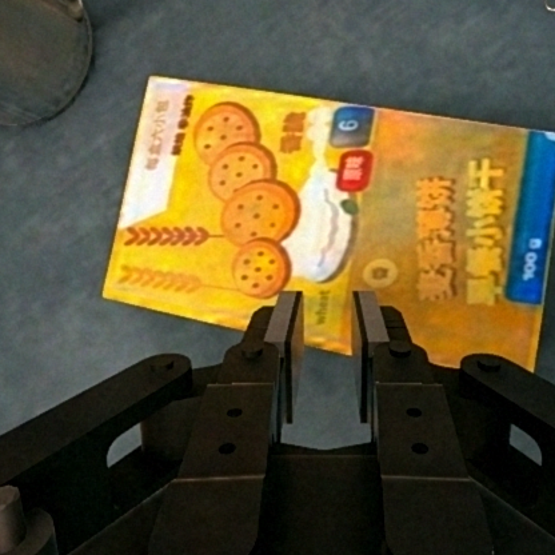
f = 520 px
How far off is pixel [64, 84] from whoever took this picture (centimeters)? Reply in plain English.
Looking through the camera, pixel [64, 84] is about 24.2 centimeters away.
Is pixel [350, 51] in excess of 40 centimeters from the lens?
no
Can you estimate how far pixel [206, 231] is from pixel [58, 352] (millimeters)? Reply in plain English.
The distance from pixel [58, 352] to pixel [206, 231] is 108 millimeters.
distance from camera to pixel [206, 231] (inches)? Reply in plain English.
Looking through the camera, pixel [206, 231] is about 7.7 inches away.
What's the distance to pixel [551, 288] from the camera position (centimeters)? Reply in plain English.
Along the camera's viewing axis, pixel [551, 288] is 19.3 centimeters out.
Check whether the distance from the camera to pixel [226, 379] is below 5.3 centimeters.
no
